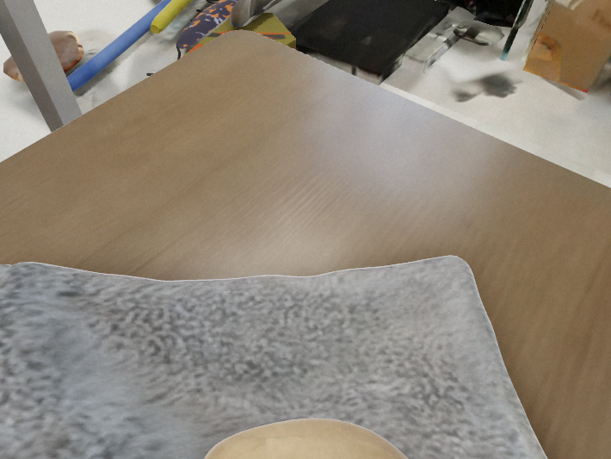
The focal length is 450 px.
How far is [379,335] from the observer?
0.491ft

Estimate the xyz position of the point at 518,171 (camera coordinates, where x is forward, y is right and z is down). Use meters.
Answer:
(0.228, 0.110, -0.030)

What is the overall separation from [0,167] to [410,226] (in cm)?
19.5

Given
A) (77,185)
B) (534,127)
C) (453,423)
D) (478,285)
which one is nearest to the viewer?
(453,423)

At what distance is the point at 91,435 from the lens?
11.7cm

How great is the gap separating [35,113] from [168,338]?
4.693 feet

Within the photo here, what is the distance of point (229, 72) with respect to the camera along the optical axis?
271mm

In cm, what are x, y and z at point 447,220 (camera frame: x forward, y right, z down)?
(20.6, 6.6, -0.4)

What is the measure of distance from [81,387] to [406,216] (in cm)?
14.5

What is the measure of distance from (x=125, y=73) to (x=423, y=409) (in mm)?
1549

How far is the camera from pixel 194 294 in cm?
15.2

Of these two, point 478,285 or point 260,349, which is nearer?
point 260,349

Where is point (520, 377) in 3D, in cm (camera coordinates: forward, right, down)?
(16.1, 7.8, 5.4)

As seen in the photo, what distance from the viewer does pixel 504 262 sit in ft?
0.632

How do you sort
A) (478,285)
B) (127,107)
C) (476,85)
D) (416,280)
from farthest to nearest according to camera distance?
1. (476,85)
2. (127,107)
3. (478,285)
4. (416,280)

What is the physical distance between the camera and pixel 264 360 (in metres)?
0.145

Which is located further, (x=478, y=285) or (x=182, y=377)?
(x=478, y=285)

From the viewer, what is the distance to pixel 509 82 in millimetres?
1507

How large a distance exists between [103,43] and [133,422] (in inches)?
67.18

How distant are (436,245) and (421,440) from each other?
0.089 metres

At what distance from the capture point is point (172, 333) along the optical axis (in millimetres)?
144

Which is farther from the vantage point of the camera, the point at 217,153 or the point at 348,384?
the point at 217,153

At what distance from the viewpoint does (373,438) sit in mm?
84
